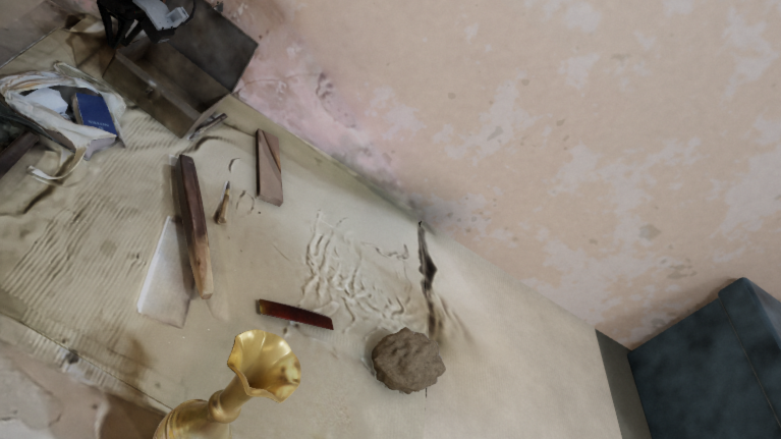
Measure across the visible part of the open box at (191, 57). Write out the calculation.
Real size ≈ 24.0 cm
Endpoints: (137, 105), (233, 22)
Size in the image = √((233 - 137)² + (105 - 22)²) = 127 px
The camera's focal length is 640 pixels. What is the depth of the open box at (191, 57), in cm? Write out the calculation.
Depth = focal length · real size / size in the image = 640 · 24.0 / 127 = 120.9 cm
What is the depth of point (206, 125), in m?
1.26
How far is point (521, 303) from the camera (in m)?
1.58
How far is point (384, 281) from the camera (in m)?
1.31
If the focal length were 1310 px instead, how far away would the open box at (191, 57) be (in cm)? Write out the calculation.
Depth = focal length · real size / size in the image = 1310 · 24.0 / 127 = 247.6 cm
